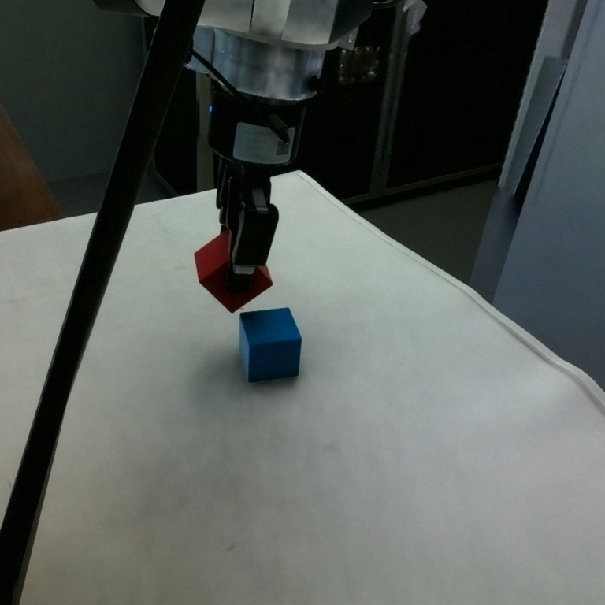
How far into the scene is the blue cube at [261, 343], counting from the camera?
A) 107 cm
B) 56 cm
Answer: B
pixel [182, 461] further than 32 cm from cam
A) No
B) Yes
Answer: B
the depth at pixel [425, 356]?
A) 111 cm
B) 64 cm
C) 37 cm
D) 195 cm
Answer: B
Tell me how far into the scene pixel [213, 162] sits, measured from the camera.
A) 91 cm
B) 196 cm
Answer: B
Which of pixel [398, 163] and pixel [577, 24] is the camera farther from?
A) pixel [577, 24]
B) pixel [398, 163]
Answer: B
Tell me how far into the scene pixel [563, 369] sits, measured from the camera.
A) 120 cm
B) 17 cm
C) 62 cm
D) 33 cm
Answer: C
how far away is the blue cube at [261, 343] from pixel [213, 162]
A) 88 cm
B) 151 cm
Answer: B
